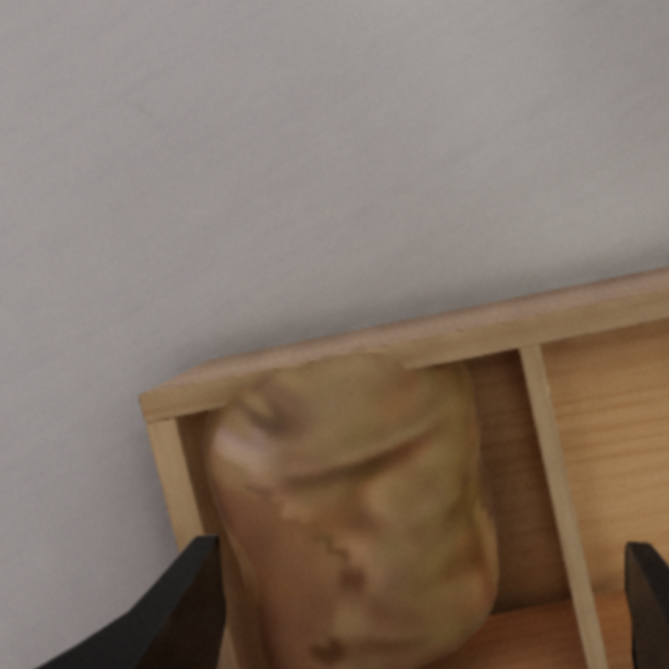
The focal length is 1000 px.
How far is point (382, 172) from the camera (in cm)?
24.5
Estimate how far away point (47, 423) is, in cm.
25.3
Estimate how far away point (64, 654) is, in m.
0.124
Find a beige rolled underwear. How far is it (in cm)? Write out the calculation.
Pixel: (392, 560)
Edges: (231, 542), (489, 486)
Size in the image = √((489 − 231)² + (542 − 486)²) = 264 px
True size ≈ 5.9 cm
Distance = focal length × true size / size in the image = 1000 × 5.9 / 264 = 22.3 cm
